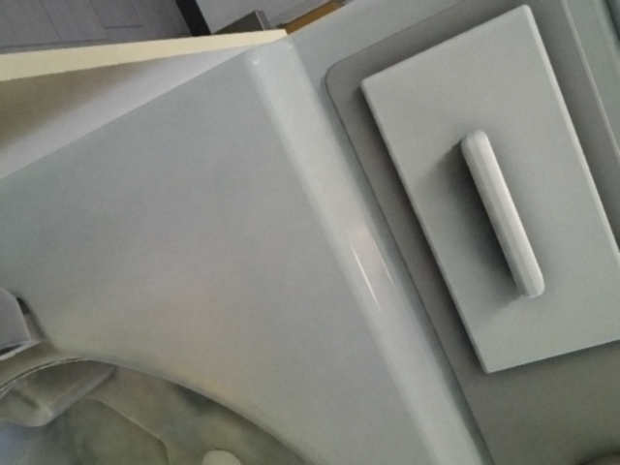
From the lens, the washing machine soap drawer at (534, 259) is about 17.7cm away.
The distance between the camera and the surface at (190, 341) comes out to 21.4cm.
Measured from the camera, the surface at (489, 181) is 16.9cm away.
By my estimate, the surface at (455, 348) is 20.5cm from the camera.
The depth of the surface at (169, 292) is 20.9cm.
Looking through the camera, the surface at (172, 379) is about 22.2cm away.
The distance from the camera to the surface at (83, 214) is 20.8cm.
